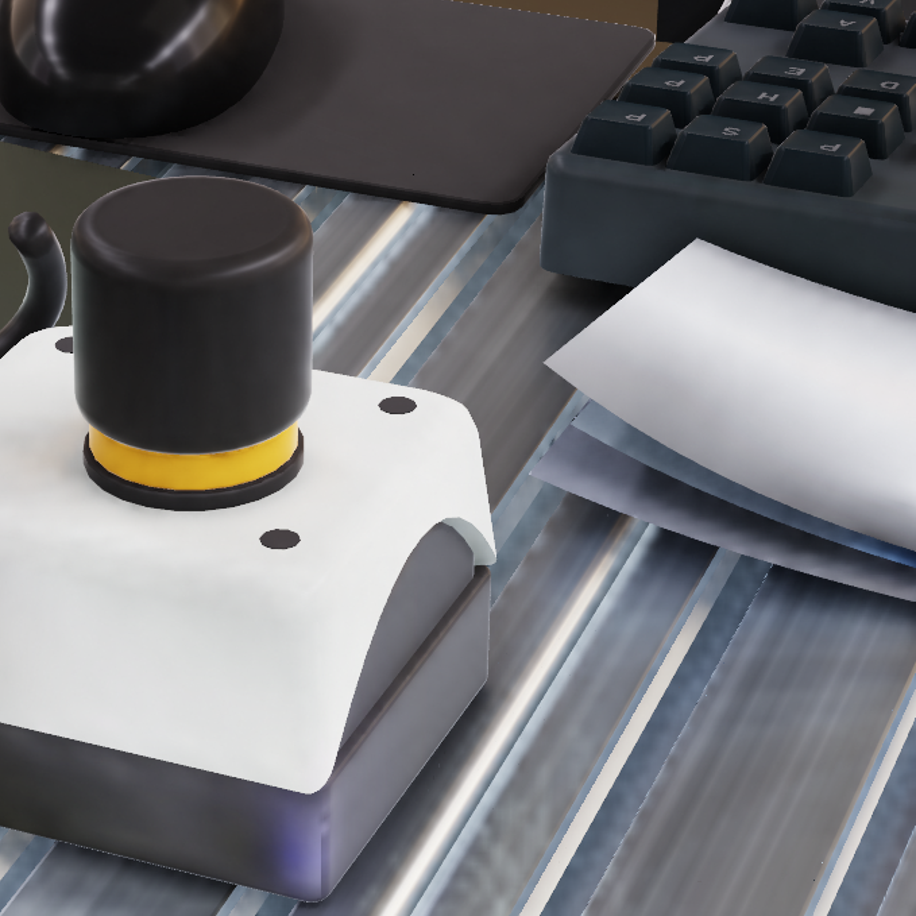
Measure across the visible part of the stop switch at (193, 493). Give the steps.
Real span ≈ 10.3 cm
Edges: (105, 852), (269, 187)
Span in pixels = √((269 - 105)² + (852 - 187)²) = 685 px
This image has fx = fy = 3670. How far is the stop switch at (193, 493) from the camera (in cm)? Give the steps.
Distance = focal length · real span / span in pixels = 3670 · 10.3 / 685 = 55.2 cm
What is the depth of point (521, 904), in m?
0.54
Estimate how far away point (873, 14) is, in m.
0.78
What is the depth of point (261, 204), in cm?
53.8
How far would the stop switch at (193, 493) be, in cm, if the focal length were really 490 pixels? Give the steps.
Distance = focal length · real span / span in pixels = 490 · 10.3 / 685 = 7.4 cm
